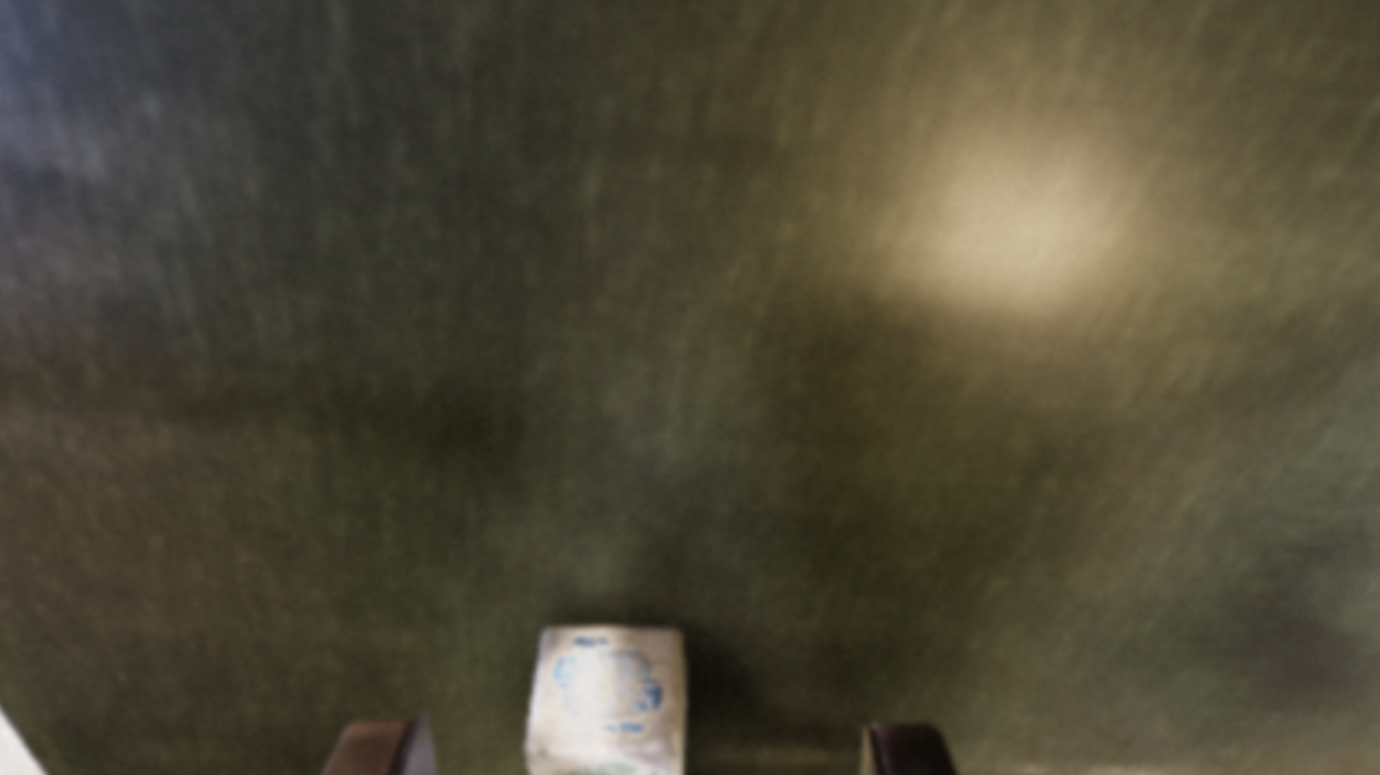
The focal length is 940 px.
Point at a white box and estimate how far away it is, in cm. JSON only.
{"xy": [632, 753], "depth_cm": 9.5}
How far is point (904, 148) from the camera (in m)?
0.071
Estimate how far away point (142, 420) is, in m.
0.088
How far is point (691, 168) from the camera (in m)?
0.071
